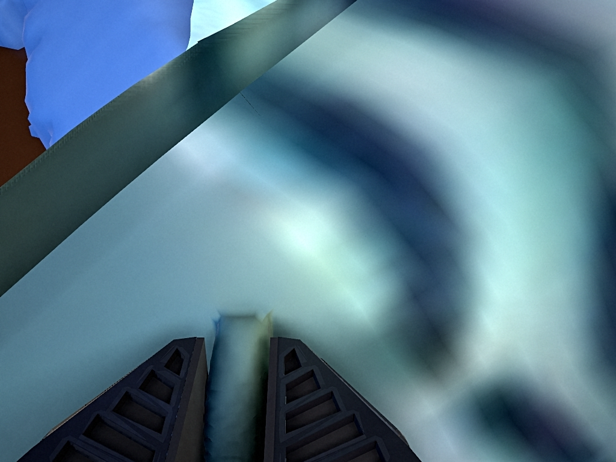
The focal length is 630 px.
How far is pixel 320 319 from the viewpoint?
0.103 metres

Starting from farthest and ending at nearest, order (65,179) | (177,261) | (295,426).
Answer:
1. (65,179)
2. (177,261)
3. (295,426)

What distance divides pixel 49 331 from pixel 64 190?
0.072 m

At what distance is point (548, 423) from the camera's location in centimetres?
11.4

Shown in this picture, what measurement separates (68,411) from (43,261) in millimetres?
25

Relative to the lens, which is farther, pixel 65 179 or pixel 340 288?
pixel 65 179

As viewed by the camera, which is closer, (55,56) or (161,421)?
(161,421)

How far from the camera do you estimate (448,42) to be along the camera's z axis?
109 millimetres

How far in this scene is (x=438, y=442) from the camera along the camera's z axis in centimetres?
11.1

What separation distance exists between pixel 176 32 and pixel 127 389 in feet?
1.404

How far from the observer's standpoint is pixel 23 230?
170 millimetres

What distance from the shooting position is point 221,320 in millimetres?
98

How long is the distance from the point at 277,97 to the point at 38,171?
0.254 ft

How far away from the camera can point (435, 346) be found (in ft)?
0.356

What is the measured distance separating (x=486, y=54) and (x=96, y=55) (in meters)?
0.455

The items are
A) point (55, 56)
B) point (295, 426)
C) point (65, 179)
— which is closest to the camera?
point (295, 426)

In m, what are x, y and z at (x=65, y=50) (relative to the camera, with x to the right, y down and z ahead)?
(-0.203, -0.151, 0.528)

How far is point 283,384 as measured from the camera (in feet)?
0.270

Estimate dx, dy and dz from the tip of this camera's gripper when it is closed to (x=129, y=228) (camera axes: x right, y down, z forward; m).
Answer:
(-0.019, -0.028, 0.007)

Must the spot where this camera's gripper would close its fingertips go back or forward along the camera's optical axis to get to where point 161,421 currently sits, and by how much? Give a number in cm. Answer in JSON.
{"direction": "back", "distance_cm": 1.7}

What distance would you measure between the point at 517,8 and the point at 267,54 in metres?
0.063

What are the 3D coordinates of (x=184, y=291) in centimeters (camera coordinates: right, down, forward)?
(-2.0, 1.0, 10.1)

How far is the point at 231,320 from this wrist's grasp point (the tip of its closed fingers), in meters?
0.014

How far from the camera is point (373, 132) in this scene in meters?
0.105

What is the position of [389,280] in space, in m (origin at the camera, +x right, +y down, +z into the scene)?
(0.014, 0.008, 0.105)

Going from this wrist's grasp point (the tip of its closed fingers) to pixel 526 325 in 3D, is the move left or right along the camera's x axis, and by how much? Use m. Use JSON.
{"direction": "right", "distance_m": 0.049}
